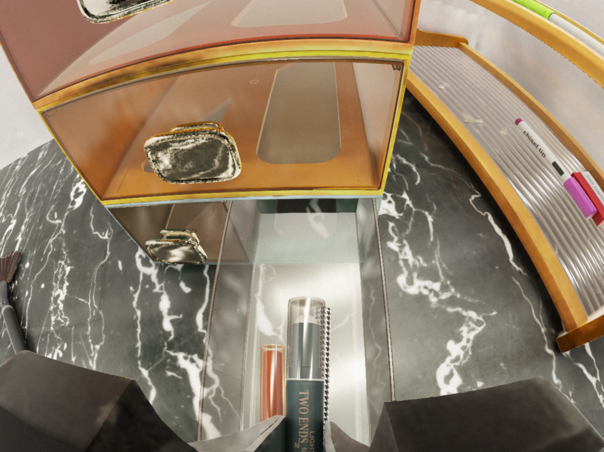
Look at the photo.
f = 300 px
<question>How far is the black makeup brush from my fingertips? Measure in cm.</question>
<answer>35.1</answer>
